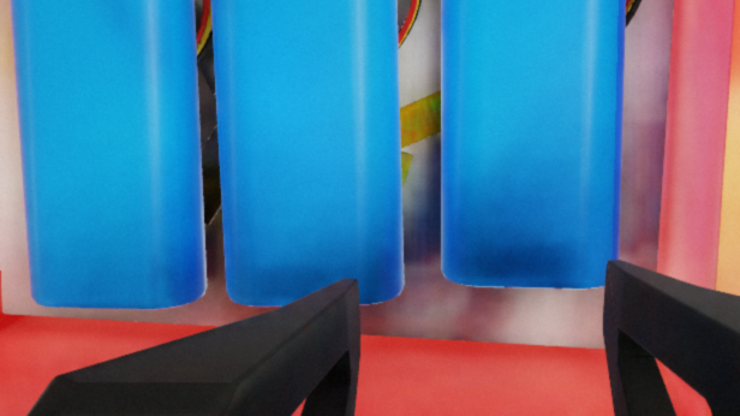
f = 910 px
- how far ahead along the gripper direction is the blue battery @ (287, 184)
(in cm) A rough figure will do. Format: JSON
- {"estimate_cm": 2}
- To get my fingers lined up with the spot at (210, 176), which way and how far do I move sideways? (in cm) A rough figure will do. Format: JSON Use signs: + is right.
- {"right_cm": -6}
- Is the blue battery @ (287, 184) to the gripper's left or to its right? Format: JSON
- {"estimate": "left"}
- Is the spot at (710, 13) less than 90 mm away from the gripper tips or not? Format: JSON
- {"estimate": true}
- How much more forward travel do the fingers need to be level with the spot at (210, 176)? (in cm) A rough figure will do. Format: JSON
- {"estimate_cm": 4}
